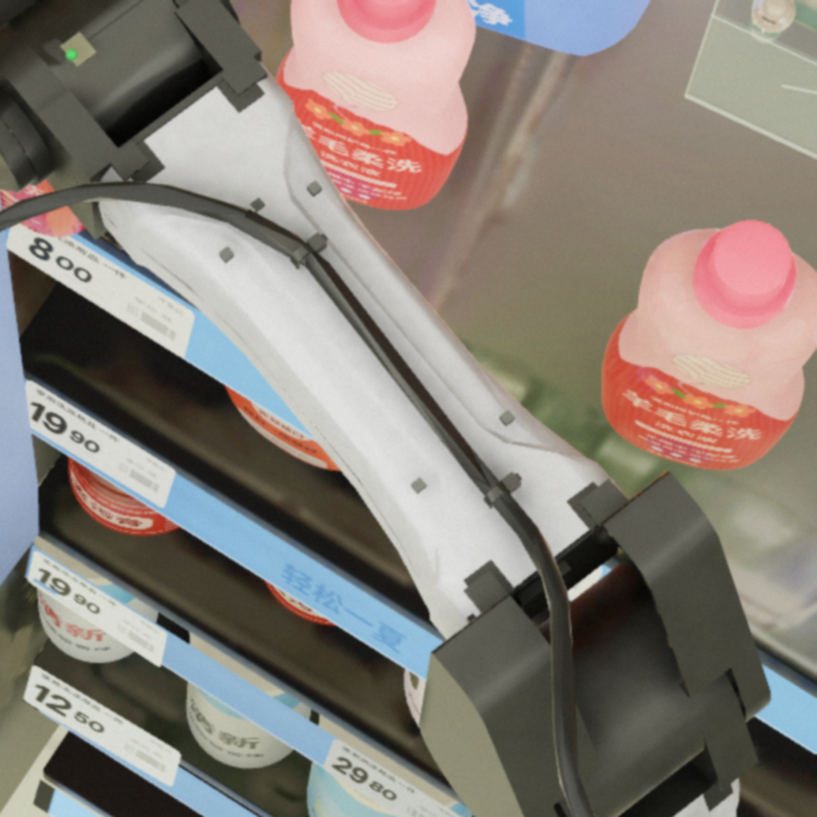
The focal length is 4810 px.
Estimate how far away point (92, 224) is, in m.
1.495
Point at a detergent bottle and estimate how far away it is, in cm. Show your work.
Location: (712, 388)
Opposite edges: (620, 321), (803, 379)
Size in pixels = √((803 - 620)² + (379 - 321)²) = 192 px
Actual size ≈ 7.2 cm
Distance from the camera = focal length × actual size / size in pixels = 4810 × 7.2 / 192 = 180.4 cm
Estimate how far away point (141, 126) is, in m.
1.474
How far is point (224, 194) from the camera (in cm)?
145.0
